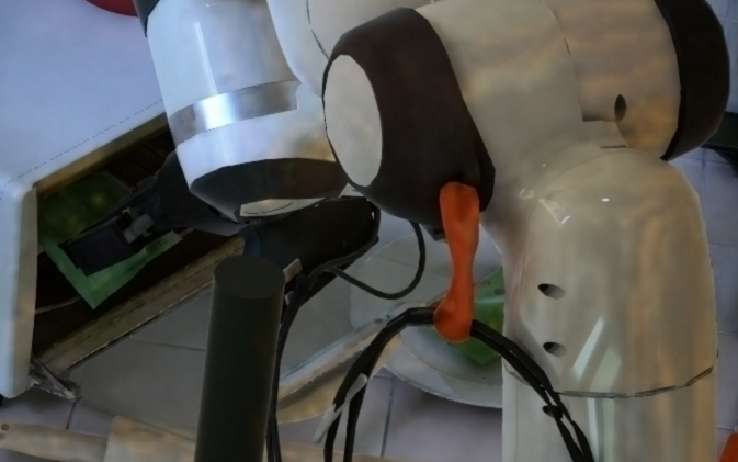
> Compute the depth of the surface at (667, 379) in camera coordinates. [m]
1.56 metres
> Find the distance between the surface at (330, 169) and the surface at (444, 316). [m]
0.43 metres
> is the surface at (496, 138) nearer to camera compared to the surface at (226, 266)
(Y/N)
N
